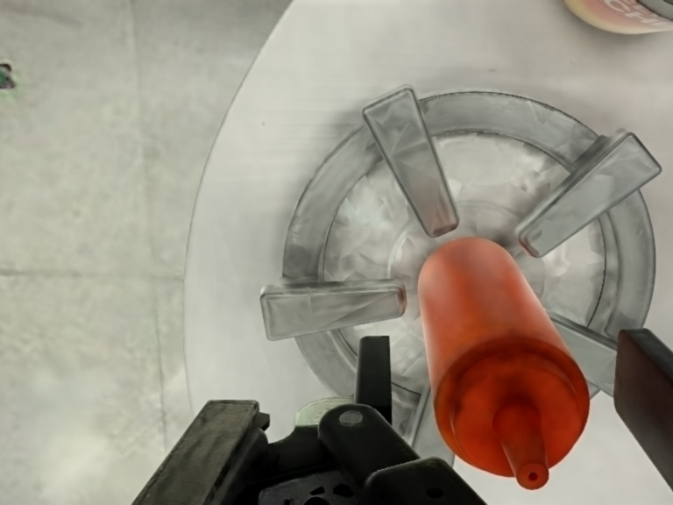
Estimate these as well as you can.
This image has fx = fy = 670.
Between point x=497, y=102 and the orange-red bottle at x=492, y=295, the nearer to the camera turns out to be the orange-red bottle at x=492, y=295.
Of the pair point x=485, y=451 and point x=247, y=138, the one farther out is point x=247, y=138.
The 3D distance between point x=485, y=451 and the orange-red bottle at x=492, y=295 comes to 42 mm.
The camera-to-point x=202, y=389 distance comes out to 264 mm.
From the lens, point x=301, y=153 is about 236 mm away.
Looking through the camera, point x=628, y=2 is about 171 mm away.
